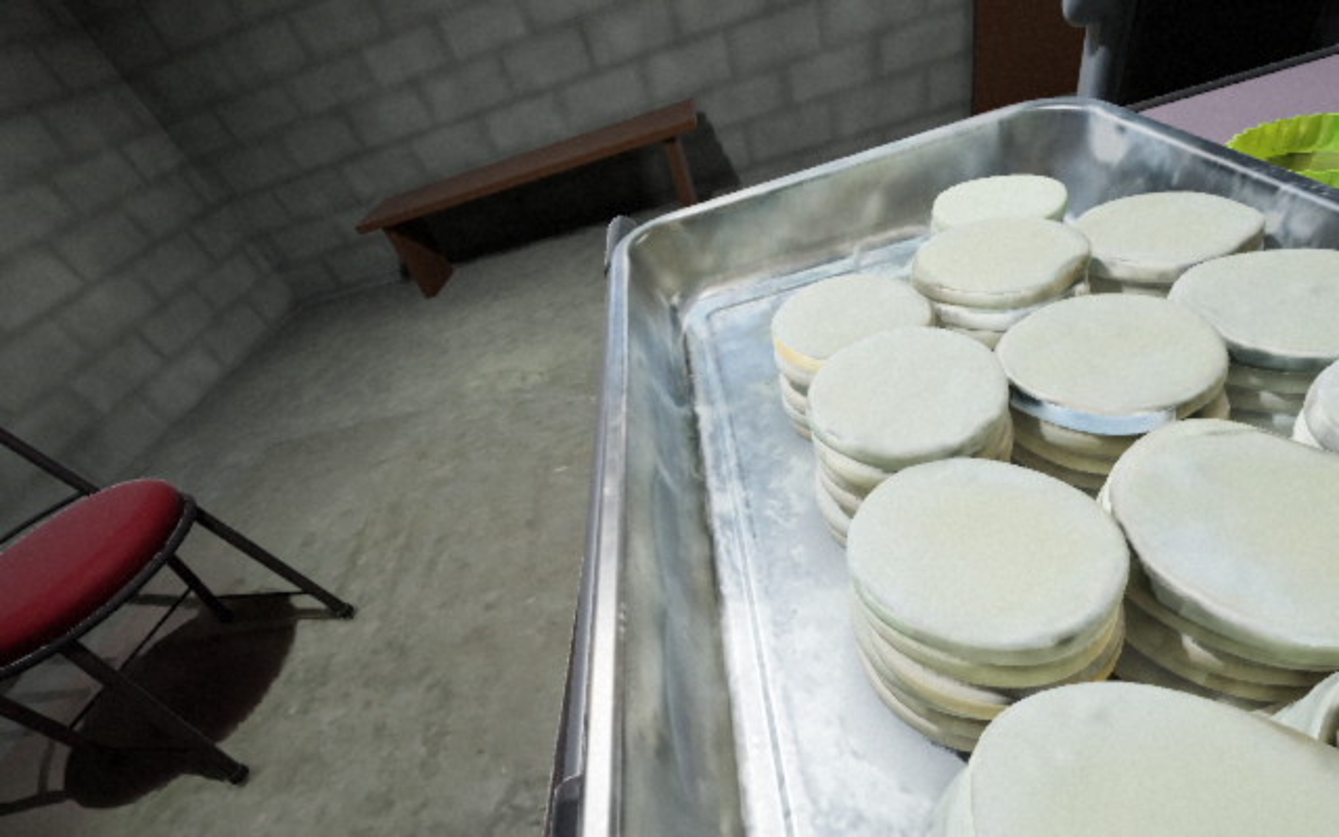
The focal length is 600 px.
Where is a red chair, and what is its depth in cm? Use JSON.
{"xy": [111, 553], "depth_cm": 100.4}
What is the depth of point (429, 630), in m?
1.289
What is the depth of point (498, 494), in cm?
158.9
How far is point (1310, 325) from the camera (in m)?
0.209
